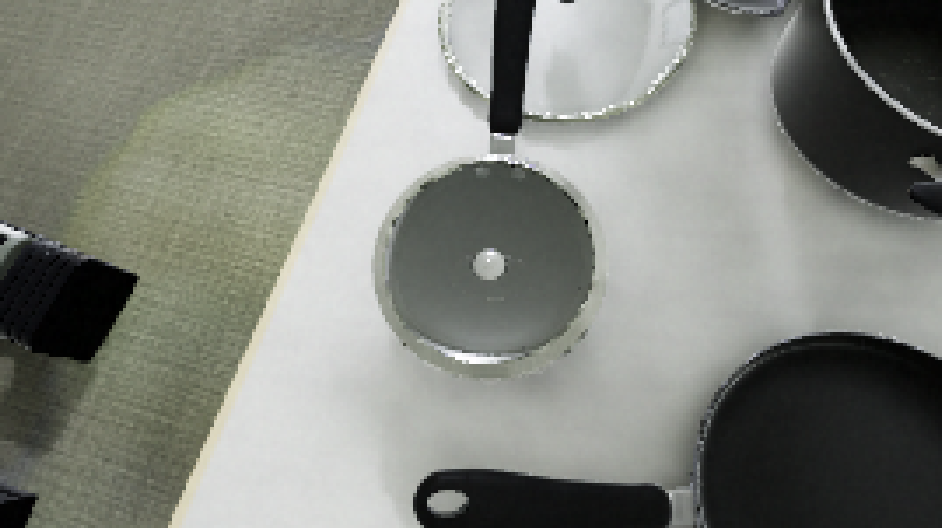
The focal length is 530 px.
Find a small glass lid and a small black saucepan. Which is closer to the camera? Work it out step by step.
Small glass lid: pixel (453, 295), depth ~ 34.2 cm
Small black saucepan: pixel (513, 29), depth ~ 38.0 cm
Depths: 34.2 < 38.0
Closer to the camera: small glass lid
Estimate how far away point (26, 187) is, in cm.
103.4
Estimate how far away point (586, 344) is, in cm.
38.9
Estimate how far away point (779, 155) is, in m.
0.423
